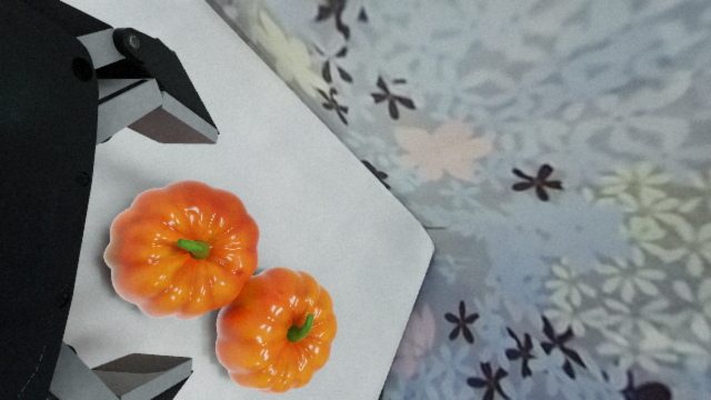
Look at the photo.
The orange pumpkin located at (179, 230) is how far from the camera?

7.4 inches.

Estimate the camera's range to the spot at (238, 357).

8.2 inches.

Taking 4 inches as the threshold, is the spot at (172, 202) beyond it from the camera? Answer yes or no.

Yes.

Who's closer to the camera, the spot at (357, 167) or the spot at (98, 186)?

The spot at (98, 186).

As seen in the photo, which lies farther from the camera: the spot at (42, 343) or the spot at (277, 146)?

The spot at (277, 146).

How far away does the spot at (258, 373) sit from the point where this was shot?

8.3 inches.

